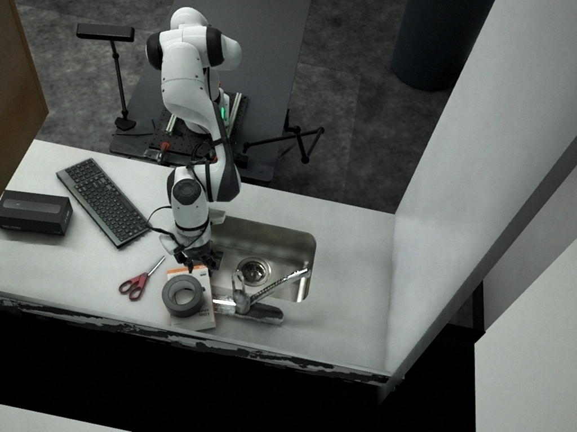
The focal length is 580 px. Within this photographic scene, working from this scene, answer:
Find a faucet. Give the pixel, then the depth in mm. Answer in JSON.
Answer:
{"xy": [283, 283], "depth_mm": 1717}

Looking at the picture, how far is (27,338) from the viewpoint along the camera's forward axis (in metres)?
1.969

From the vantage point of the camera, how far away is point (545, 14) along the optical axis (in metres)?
1.017

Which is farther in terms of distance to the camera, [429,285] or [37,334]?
[37,334]

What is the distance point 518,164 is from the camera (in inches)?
39.29

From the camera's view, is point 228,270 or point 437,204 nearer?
point 437,204

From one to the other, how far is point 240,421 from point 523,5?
76.20 inches

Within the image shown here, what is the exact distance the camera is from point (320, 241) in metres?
1.962

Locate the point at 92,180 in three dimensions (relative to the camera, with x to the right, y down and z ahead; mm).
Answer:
(-662, -119, 1972)

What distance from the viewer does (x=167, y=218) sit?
1.942 meters

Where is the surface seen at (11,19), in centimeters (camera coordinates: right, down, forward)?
(-58.0, -41.2, 122.4)

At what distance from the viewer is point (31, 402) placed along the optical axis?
239.1 centimetres

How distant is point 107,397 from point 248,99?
1366 mm

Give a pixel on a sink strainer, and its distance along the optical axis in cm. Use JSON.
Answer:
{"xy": [254, 276], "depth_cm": 206.4}

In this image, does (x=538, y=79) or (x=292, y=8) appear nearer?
(x=538, y=79)

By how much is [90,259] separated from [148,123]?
627 millimetres

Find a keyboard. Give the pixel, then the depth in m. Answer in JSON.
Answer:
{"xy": [90, 189], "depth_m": 1.948}

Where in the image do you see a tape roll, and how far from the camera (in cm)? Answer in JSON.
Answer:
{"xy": [192, 308], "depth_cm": 167.2}

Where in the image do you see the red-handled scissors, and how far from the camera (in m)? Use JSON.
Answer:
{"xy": [136, 279], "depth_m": 1.792}

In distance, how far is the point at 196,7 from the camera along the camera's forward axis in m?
2.645

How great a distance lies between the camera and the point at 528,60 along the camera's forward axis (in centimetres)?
105.3

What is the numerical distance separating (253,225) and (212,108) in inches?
23.79
